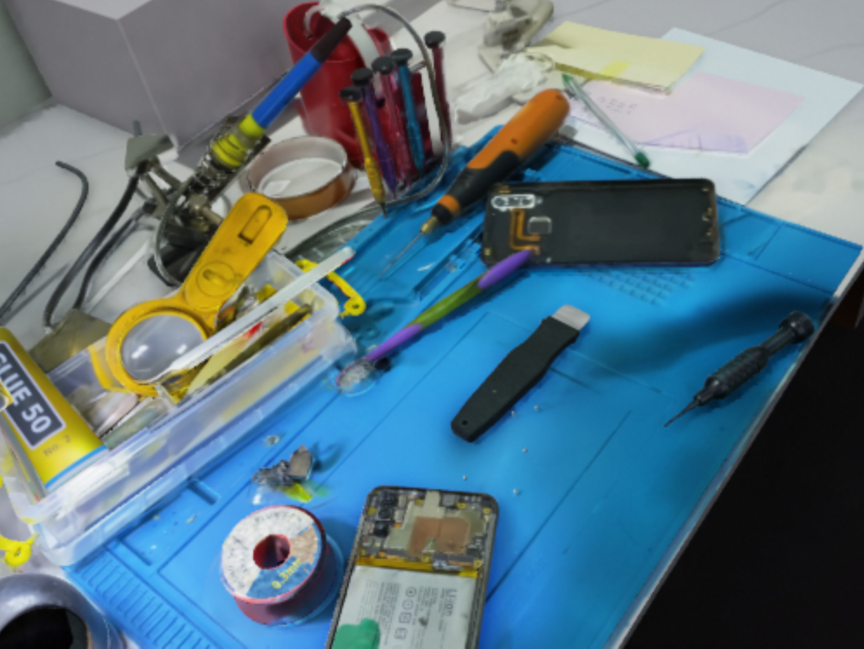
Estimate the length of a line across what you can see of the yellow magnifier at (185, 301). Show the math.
Real span: about 14.9 cm
Opposite edges: (117, 380), (274, 201)
Apparent span = sqrt((274 - 117)^2 + (380 - 201)^2) = 238 px
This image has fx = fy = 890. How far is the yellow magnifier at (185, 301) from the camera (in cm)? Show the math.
Depth = focal length * real span / apparent span = 890 * 14.9 / 238 = 55.7 cm
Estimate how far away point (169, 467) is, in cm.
51.4
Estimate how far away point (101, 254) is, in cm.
68.3
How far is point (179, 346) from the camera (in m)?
0.55
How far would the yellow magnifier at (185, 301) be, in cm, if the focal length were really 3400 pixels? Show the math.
Depth = focal length * real span / apparent span = 3400 * 14.9 / 238 = 212.9 cm
